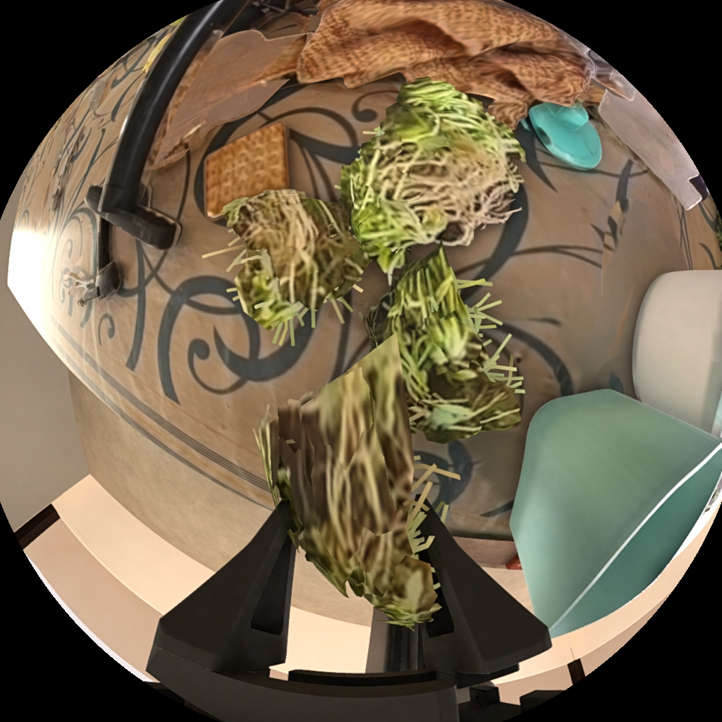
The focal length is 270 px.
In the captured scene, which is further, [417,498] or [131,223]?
[131,223]

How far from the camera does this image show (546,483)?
0.12 m

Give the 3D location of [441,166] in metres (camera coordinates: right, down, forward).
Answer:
(0.034, -0.083, 0.089)

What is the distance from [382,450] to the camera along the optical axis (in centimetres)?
8.3

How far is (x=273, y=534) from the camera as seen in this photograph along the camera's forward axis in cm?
7.2

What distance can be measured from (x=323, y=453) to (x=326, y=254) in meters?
0.08

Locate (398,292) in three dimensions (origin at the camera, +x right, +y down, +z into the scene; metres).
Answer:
(0.018, -0.032, 0.120)

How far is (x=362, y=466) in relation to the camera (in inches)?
3.06

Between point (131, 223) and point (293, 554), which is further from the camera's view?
point (131, 223)

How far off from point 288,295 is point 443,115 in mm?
105

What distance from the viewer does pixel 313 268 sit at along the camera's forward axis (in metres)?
0.10

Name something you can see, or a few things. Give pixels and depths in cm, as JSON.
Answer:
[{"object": "long black bar", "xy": [130, 176], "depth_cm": 10.8}, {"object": "teal lid", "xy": [580, 154], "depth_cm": 9.9}, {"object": "mint green plastic container", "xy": [602, 521], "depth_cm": 6.2}]

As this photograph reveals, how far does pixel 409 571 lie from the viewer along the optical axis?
60 millimetres

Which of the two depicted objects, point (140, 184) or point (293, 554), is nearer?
point (293, 554)

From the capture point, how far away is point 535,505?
130 mm

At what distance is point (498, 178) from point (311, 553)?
7.28 inches

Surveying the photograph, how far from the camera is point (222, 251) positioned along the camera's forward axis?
0.383ft

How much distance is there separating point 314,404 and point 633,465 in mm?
137
